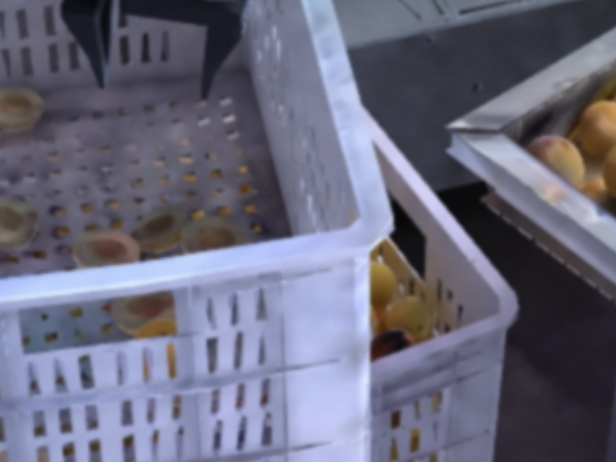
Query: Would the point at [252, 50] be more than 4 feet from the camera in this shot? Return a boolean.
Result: true
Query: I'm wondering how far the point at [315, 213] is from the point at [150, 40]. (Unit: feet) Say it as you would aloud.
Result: one foot
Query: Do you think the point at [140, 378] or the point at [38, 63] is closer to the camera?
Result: the point at [140, 378]
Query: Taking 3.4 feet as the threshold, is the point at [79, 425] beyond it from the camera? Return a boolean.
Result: true
